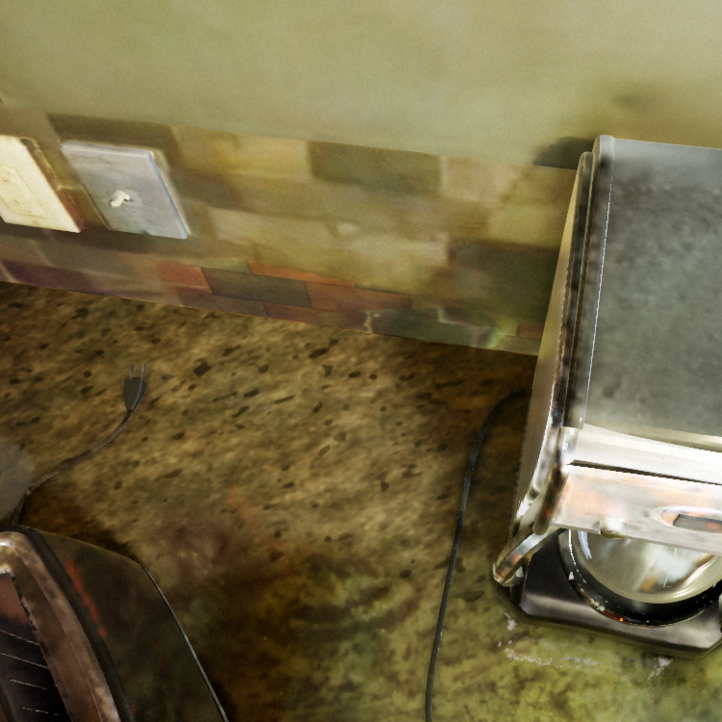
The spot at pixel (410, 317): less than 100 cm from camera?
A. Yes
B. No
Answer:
A
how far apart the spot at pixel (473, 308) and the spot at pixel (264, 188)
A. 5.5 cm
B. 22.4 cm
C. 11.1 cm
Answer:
B
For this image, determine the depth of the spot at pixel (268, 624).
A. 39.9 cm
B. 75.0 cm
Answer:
B
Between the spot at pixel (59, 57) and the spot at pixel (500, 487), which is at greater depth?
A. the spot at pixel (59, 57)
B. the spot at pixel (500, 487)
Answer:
B
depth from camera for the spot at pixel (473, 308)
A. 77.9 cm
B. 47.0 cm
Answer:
A
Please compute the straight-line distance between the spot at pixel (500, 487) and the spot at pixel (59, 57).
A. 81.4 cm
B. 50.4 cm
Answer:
B
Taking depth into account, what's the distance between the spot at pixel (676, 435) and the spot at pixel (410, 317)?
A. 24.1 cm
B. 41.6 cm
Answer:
B
